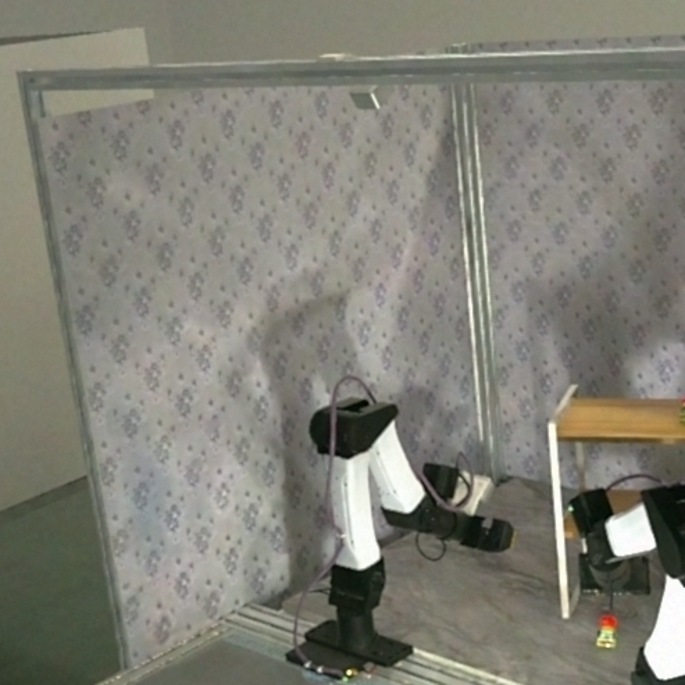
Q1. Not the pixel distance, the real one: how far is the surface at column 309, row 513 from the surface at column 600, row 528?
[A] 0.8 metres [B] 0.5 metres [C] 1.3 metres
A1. A

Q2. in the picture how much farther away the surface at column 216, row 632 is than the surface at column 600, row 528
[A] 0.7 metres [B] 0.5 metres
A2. B

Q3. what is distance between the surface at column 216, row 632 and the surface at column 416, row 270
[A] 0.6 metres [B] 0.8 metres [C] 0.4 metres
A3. B

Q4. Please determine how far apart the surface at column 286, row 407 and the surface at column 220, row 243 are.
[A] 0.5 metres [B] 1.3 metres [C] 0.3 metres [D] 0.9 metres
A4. C

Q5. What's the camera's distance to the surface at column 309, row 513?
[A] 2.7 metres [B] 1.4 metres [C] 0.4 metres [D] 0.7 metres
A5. A

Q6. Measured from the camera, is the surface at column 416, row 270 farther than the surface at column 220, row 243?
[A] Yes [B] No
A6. A

